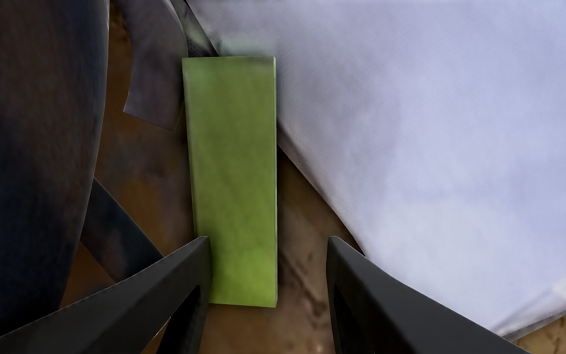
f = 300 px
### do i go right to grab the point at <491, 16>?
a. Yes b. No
a

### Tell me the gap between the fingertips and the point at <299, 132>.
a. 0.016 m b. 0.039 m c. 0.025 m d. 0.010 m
b

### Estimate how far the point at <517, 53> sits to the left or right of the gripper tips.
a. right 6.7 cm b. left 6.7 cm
a

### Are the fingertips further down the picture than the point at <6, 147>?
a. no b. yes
b

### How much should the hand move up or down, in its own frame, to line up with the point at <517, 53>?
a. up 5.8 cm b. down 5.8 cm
a

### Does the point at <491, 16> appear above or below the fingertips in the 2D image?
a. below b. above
b

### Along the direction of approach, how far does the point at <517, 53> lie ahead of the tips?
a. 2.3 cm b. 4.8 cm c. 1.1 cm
c

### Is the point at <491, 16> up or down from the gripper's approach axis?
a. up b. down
a

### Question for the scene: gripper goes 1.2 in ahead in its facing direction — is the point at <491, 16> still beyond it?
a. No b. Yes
a

